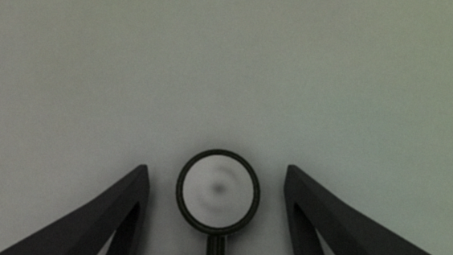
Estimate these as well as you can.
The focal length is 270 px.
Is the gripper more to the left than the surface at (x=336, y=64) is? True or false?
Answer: true
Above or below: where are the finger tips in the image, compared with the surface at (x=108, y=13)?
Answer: below
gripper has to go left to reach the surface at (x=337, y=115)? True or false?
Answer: false
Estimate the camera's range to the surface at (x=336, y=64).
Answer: 0.161 meters
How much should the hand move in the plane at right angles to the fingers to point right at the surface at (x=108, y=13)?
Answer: 0.074 meters left, 0.049 meters up
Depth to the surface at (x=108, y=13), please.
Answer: 0.179 meters
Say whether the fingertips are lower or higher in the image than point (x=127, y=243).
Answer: higher
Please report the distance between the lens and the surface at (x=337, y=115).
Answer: 0.144 meters
